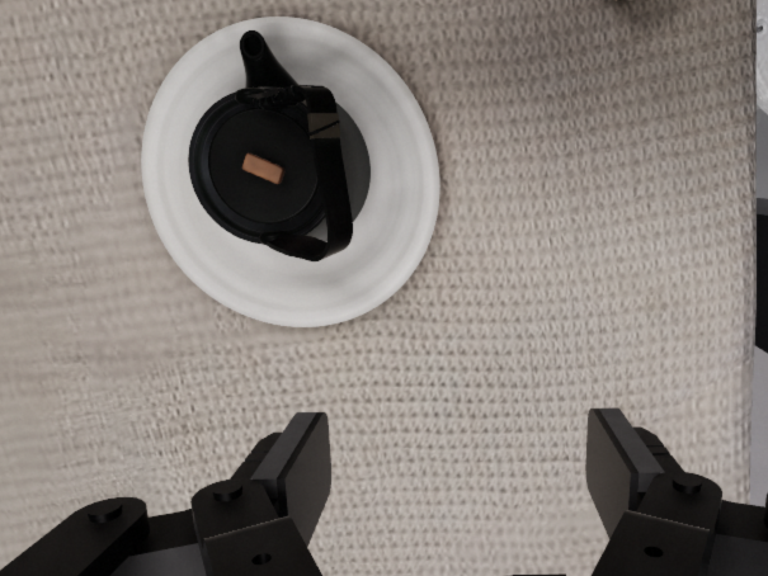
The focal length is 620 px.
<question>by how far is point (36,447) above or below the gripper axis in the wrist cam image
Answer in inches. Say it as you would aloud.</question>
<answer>Down: five inches</answer>
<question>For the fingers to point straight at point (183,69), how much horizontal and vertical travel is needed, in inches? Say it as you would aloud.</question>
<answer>Left: six inches, then up: five inches</answer>
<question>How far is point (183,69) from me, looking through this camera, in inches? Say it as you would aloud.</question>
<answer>Fourteen inches</answer>
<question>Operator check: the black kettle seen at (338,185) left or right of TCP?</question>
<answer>Left</answer>
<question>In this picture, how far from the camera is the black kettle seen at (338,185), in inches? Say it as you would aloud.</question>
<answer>Eleven inches</answer>
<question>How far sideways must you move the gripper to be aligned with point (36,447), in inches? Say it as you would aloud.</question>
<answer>Left: twelve inches</answer>
